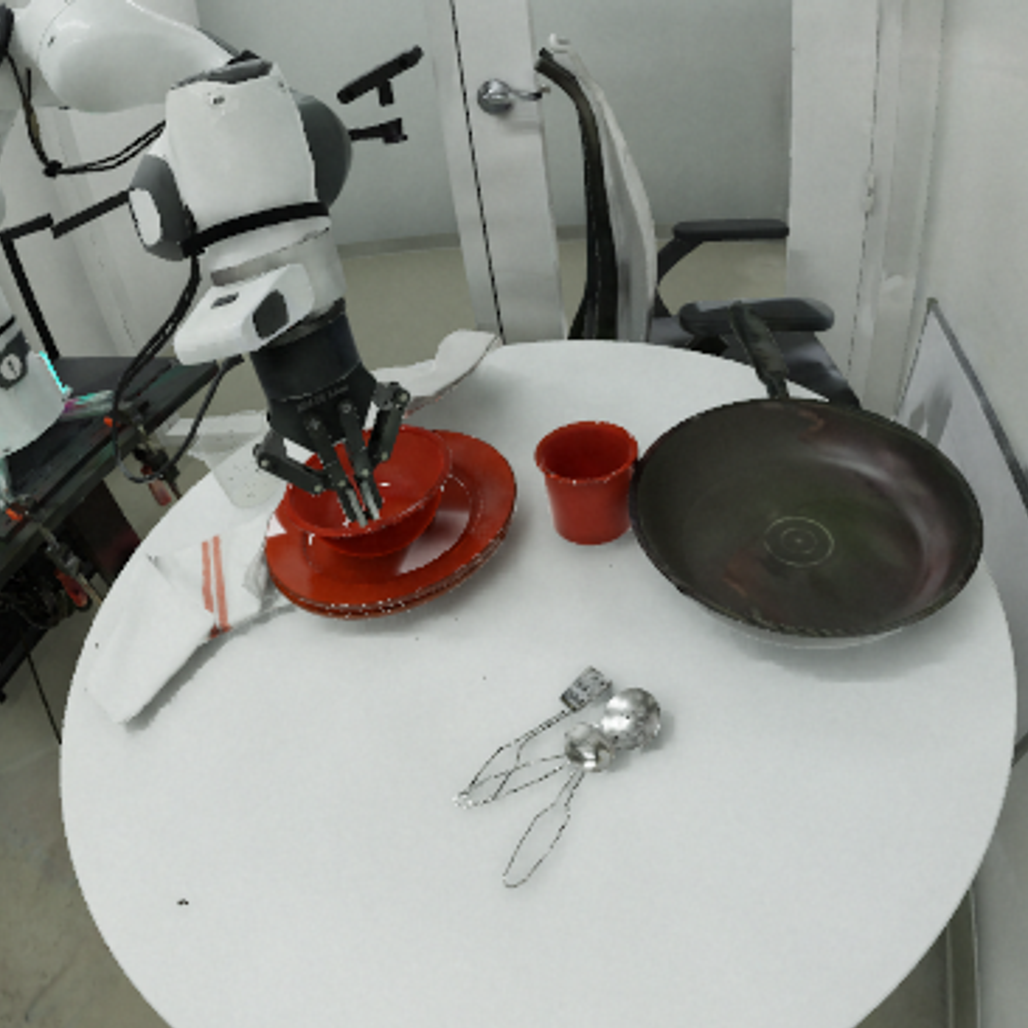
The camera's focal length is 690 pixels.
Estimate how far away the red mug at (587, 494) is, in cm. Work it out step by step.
Actual size ≈ 11.5 cm
Endpoints: (587, 421), (587, 544)
Apparent size = 544 − 421 = 123 px
Distance = focal length × actual size / apparent size = 690 × 11.5 / 123 = 64.5 cm
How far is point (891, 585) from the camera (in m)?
0.569
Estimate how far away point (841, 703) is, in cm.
49.5
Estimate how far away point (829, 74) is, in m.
1.195
